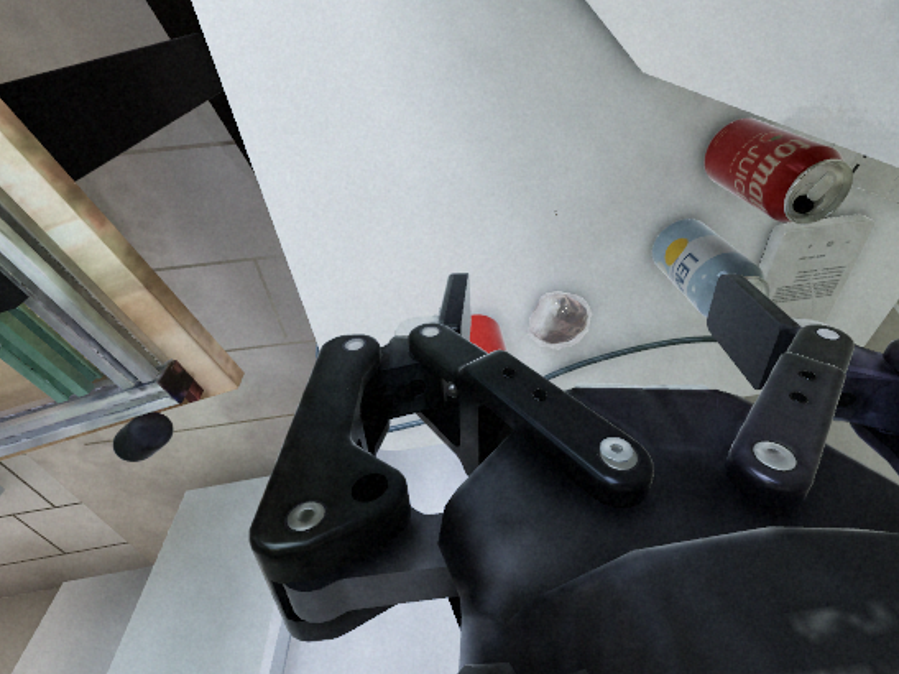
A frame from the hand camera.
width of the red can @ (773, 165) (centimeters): 7
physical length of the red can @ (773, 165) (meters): 0.12
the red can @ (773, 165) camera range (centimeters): 37
